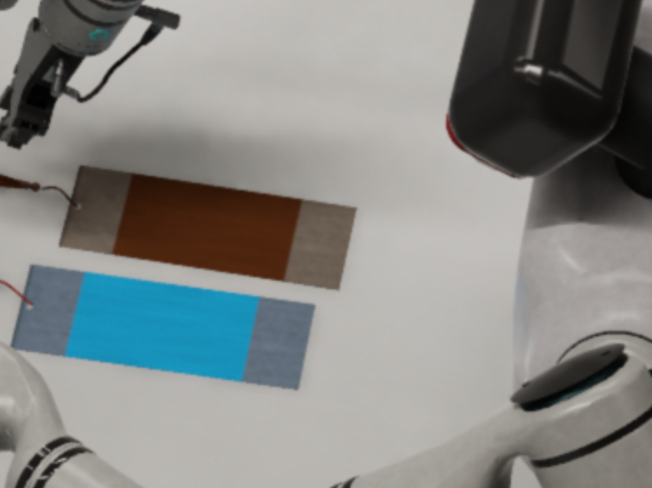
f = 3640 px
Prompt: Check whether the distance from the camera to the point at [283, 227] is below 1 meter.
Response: no

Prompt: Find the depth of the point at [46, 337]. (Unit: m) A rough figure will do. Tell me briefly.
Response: Approximately 2.6 meters.

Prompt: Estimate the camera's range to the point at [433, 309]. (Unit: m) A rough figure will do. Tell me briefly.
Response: Maybe 2.6 meters.

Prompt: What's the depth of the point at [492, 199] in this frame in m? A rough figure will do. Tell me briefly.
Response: About 2.7 meters.

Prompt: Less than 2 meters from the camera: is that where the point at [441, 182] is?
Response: no

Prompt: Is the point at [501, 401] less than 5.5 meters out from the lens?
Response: yes

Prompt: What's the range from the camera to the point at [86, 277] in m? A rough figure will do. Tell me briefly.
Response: 2.6 meters from the camera.

